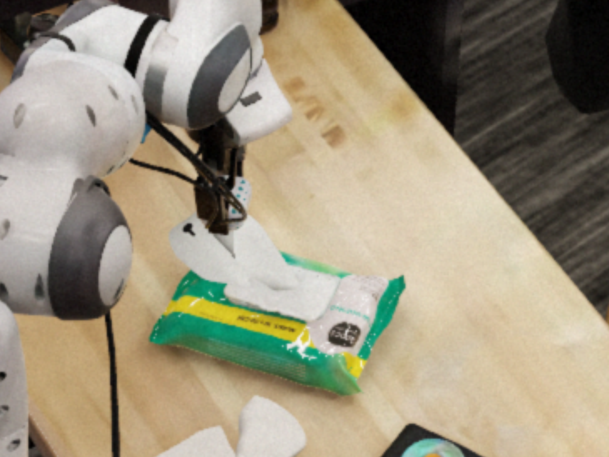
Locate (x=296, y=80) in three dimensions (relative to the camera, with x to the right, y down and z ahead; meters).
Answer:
(-0.010, -0.171, 3.512)

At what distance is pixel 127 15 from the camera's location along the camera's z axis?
2.861 metres

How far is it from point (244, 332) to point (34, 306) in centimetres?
69.4

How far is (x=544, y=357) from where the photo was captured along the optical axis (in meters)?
3.217

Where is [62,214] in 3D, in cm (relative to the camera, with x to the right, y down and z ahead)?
(-19.8, -1.2, 248.4)

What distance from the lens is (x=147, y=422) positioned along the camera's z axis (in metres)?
3.145

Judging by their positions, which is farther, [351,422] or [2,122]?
[351,422]

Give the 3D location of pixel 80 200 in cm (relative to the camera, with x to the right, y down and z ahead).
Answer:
(-18.4, -2.3, 249.2)

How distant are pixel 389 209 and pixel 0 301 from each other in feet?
3.070

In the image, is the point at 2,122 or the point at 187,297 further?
the point at 187,297

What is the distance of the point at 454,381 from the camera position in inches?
125.65

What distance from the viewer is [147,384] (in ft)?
10.439

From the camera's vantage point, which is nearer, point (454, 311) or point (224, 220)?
point (224, 220)

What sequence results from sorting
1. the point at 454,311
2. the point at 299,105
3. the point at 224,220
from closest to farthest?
the point at 224,220 → the point at 454,311 → the point at 299,105

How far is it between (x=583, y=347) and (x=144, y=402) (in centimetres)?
47.1

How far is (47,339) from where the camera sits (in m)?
3.224

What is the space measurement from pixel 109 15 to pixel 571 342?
0.681m

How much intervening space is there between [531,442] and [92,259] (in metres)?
0.804

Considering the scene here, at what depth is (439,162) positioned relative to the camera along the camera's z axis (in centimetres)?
342.1

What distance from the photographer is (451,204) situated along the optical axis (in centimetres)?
337.5

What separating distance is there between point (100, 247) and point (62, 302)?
5.6 centimetres

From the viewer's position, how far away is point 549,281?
329.5 centimetres

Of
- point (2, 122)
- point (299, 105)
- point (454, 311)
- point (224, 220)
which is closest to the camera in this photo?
point (2, 122)
